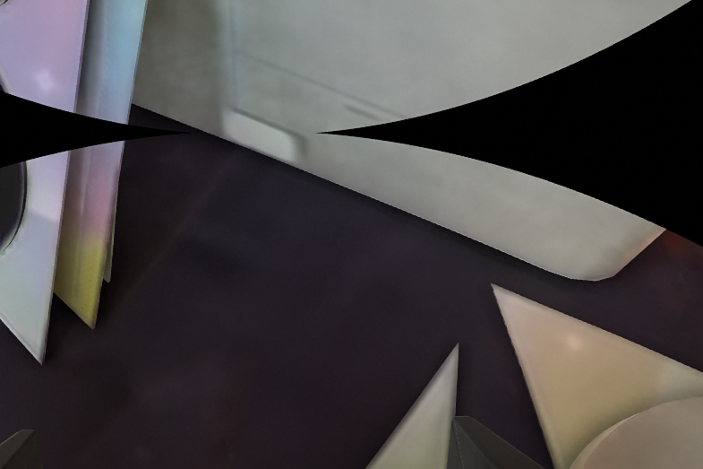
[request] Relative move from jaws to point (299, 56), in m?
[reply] right by 0.018, up by 0.027, forward by 0.168
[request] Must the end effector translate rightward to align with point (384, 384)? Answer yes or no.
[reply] Yes.
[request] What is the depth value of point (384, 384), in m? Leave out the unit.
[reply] 0.308
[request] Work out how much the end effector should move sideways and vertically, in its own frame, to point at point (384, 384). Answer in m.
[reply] right by 0.053, down by 0.102
